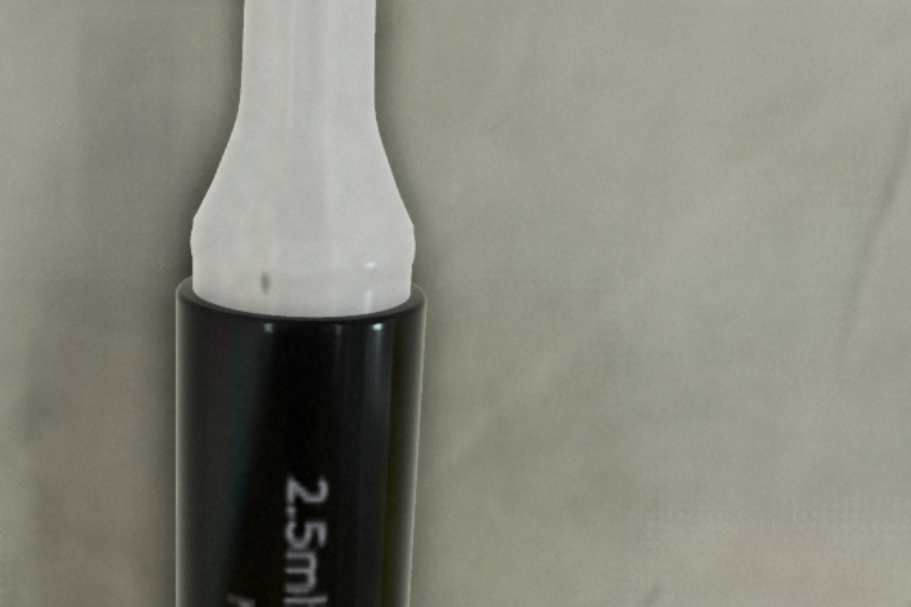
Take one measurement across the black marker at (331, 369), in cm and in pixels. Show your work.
Physical size ~ 1.4 cm
Edges: (176, 369), (422, 369)
Apparent size = 422 - 176 = 246 px
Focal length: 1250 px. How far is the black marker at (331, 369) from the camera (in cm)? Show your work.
Depth = focal length * physical size / apparent size = 1250 * 1.4 / 246 = 7.1 cm
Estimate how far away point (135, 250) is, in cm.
9.1
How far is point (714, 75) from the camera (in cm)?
8.7
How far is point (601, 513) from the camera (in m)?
0.096
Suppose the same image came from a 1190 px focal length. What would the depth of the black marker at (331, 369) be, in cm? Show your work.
Depth = focal length * physical size / apparent size = 1190 * 1.4 / 246 = 6.8 cm
